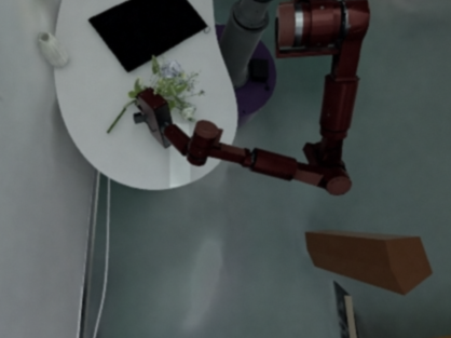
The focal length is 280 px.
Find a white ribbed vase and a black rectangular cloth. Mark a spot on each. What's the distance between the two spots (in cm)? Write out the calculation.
White ribbed vase: at (55, 52), depth ≈ 83.4 cm
Black rectangular cloth: at (133, 34), depth ≈ 97.6 cm
Difference in the image plane ≈ 22.1 cm
Depth difference = 97.6 - 83.4 = 14.2 cm
Total distance = √(difference in the image plane² + depth difference²) = √(22.1² + 14.2²) = 26.3 cm
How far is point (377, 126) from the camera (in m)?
1.900
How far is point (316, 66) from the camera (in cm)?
196.5
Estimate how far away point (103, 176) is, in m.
1.547
